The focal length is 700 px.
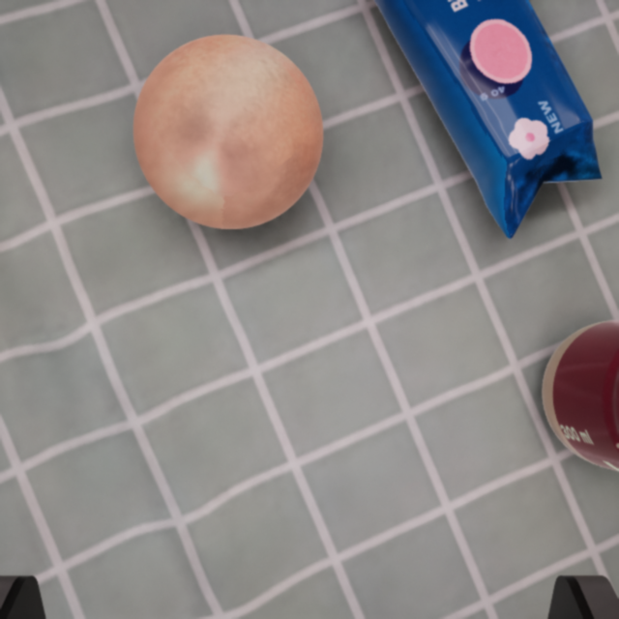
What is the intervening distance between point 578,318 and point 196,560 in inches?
6.80

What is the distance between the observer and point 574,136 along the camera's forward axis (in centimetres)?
24.5

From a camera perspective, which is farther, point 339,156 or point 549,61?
point 339,156

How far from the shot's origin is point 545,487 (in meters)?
0.274

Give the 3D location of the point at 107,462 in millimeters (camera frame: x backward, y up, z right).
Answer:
(-251, -55, -72)

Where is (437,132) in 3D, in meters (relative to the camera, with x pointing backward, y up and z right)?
(-0.276, 0.070, 0.050)

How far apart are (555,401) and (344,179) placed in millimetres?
114

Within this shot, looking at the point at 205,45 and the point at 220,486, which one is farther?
the point at 220,486

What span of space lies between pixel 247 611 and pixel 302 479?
51mm

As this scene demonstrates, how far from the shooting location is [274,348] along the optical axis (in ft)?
0.866

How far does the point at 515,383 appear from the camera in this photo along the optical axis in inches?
10.80

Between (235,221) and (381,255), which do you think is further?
(381,255)

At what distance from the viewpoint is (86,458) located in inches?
9.88

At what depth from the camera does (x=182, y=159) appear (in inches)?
8.22

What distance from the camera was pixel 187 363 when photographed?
0.258 metres

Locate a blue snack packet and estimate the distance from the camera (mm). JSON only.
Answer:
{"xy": [472, 66], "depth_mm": 243}

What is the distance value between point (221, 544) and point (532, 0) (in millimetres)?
244

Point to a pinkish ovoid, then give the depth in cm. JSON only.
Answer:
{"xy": [264, 137], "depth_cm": 20.7}

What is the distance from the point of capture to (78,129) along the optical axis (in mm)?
258
